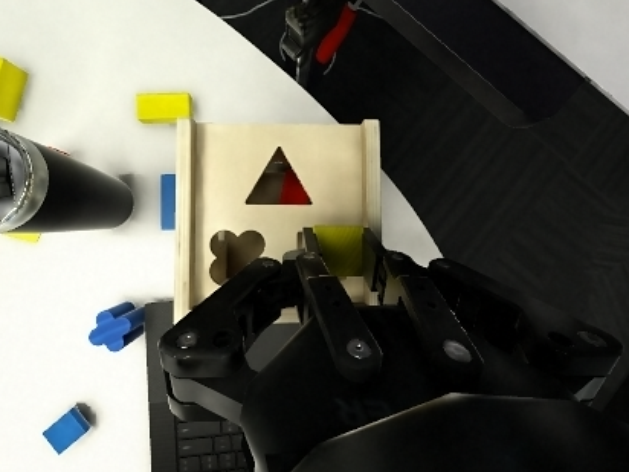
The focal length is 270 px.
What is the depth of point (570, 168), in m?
1.083
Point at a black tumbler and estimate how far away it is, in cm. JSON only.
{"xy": [87, 188], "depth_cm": 23.2}
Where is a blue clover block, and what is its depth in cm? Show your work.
Pixel: (115, 332)
Opposite edges: (96, 318), (141, 334)
Size in pixels = sqrt((141 - 96)^2 + (334 - 318)^2) = 48 px
Physical size: about 5.1 cm
Depth = focal length * physical size / size in pixels = 270 * 5.1 / 48 = 28.7 cm
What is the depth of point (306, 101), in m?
0.337
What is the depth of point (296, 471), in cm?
4.4
